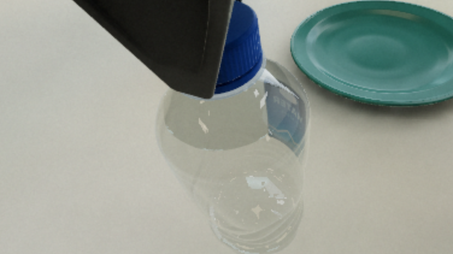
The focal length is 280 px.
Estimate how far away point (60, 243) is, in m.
0.203
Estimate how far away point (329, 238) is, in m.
0.178
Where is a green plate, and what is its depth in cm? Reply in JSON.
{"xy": [417, 45], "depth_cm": 28.3}
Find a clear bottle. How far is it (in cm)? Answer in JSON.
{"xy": [231, 163], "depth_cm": 8.7}
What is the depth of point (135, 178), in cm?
23.1
